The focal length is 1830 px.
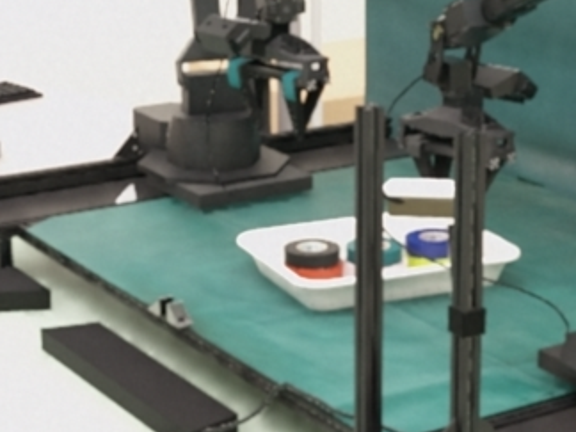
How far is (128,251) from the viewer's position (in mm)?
2349

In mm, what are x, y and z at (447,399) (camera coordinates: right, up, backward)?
(162, -186, -1864)

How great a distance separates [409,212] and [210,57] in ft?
2.682

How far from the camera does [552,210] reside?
98.83 inches

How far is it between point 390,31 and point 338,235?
0.663m

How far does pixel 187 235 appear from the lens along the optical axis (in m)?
2.414

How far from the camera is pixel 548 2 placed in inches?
100.06

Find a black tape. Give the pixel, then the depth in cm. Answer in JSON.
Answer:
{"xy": [303, 256], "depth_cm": 219.1}

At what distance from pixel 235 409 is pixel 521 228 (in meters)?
0.552

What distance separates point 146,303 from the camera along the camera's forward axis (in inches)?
85.19

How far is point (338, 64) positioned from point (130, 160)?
1316 millimetres

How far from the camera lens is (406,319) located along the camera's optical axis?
6.874ft

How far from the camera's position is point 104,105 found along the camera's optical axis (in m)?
3.540

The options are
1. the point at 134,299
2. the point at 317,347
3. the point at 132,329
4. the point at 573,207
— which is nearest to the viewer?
the point at 317,347

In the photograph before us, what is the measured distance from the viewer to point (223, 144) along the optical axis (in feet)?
8.433

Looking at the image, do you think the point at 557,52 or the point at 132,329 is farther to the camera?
the point at 557,52

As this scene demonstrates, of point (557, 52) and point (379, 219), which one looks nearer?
point (379, 219)

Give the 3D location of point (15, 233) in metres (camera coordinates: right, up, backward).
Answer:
(-0.368, -0.024, -2.476)
